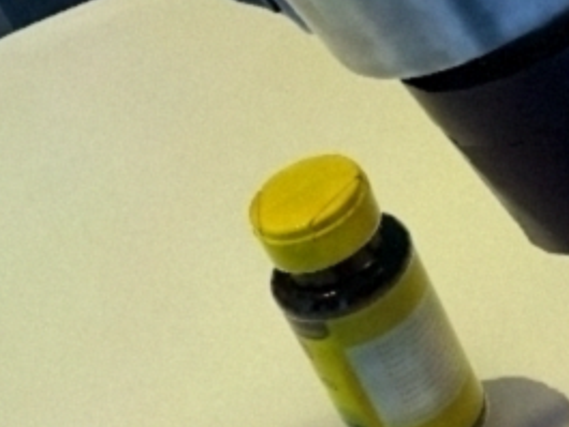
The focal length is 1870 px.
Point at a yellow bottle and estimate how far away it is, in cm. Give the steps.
Location: (372, 325)
Opposite edges: (322, 386), (450, 321)
Apparent size = sqrt((450 - 322)^2 + (386 - 321)^2) = 144 px
Physical size ≈ 4.8 cm
Depth = focal length * physical size / apparent size = 1870 * 4.8 / 144 = 62.3 cm
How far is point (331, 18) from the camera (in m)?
0.322
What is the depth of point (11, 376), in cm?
78.9
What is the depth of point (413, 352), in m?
0.616
